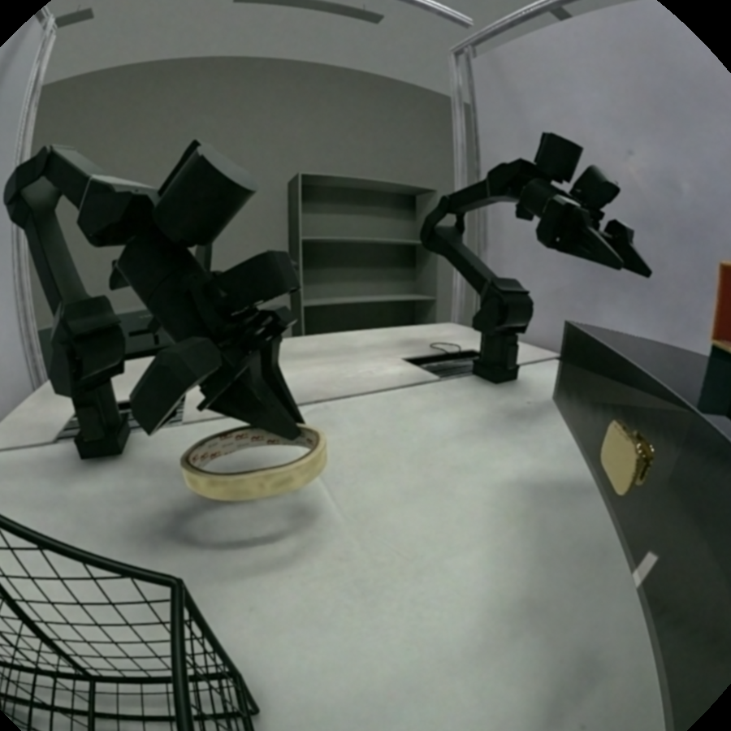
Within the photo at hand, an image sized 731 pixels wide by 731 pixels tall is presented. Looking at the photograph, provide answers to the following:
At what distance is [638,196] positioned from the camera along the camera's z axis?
1.532 ft

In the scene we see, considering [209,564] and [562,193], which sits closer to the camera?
[209,564]

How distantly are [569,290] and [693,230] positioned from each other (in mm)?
344

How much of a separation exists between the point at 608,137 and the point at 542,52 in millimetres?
333

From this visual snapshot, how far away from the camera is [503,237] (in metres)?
0.840

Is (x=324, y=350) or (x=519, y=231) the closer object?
(x=324, y=350)

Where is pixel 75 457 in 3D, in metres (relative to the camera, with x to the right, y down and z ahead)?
(-0.351, 0.108, 0.285)

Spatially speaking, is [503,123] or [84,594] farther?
[503,123]

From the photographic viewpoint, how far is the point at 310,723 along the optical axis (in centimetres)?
9.1

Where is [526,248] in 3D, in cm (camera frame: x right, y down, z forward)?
(42.5, -31.1, 77.6)

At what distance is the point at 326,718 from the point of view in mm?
94

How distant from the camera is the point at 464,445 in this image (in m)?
0.353

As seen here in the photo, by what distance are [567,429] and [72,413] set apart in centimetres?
74.0

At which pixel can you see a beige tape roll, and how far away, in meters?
(210,444), 0.230 meters

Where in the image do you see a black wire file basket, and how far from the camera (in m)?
[178, 671], 0.042 m

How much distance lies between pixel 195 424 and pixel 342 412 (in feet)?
0.646

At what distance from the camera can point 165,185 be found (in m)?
0.198

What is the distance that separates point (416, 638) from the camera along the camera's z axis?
5.61 inches

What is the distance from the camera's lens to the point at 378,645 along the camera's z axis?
0.139m
